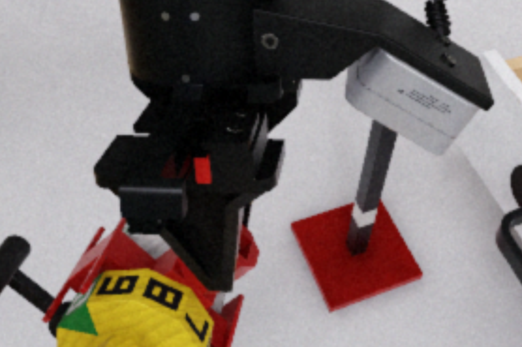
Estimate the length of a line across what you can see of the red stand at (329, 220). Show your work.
True size ≈ 7.7 cm
Opposite edges: (291, 227), (386, 210)
Size in the image = √((386 - 291)² + (227 - 210)²) = 97 px
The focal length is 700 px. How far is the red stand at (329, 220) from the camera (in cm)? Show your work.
Depth = focal length × true size / size in the image = 700 × 7.7 / 97 = 55.6 cm
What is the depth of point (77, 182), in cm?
55.9
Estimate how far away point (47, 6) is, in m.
0.684
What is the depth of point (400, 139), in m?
0.613
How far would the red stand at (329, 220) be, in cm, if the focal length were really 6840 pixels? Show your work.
Depth = focal length × true size / size in the image = 6840 × 7.7 / 97 = 543.0 cm
